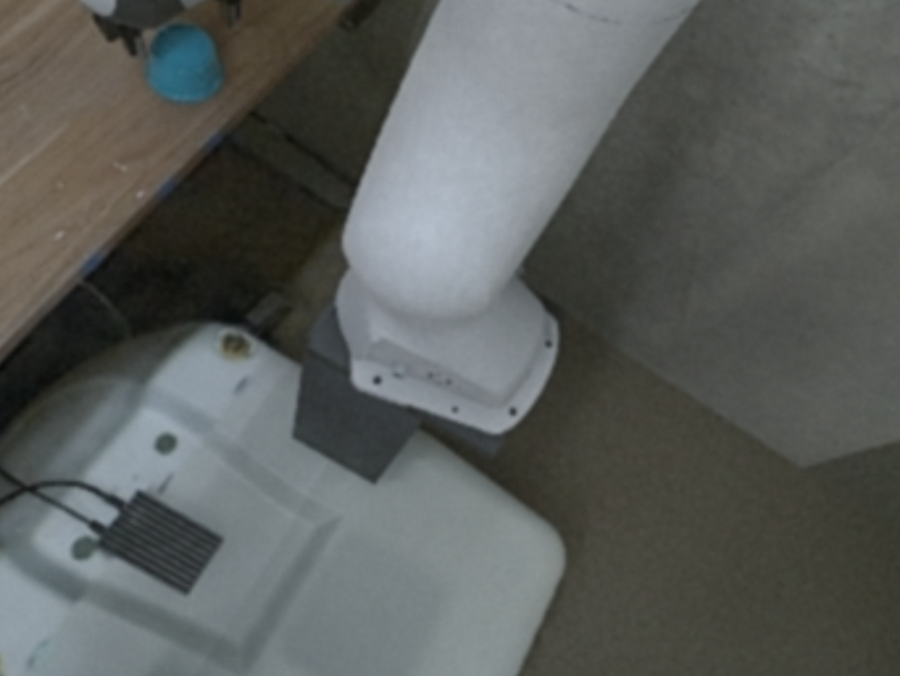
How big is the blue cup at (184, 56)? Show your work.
True span ≈ 7.9 cm
Edges: (184, 24), (184, 102)
Span in pixels = 102 − 24 = 78 px
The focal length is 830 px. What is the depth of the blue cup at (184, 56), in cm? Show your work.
Distance = focal length × true span ÷ span in pixels = 830 × 7.9 ÷ 78 = 84.1 cm
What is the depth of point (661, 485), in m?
1.737
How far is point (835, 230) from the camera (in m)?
1.219
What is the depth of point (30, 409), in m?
1.152
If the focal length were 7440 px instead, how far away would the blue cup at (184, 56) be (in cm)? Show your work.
Distance = focal length × true span ÷ span in pixels = 7440 × 7.9 ÷ 78 = 753.5 cm
